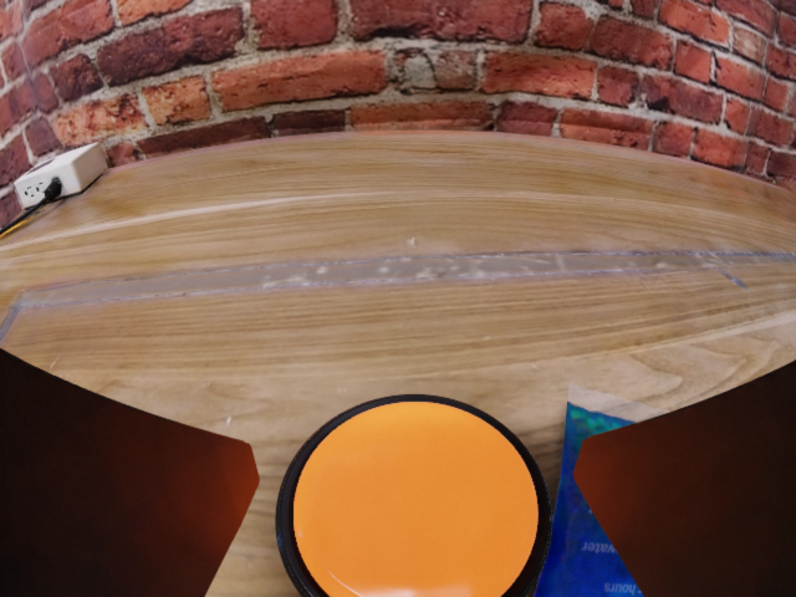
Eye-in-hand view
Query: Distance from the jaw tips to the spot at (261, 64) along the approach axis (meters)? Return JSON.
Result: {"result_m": 0.308}
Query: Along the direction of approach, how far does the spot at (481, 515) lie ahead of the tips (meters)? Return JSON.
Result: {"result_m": 0.008}
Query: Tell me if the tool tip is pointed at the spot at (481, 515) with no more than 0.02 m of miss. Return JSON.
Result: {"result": false}
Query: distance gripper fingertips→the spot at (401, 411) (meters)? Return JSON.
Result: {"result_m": 0.041}
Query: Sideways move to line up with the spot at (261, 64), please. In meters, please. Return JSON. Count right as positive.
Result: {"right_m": -0.148}
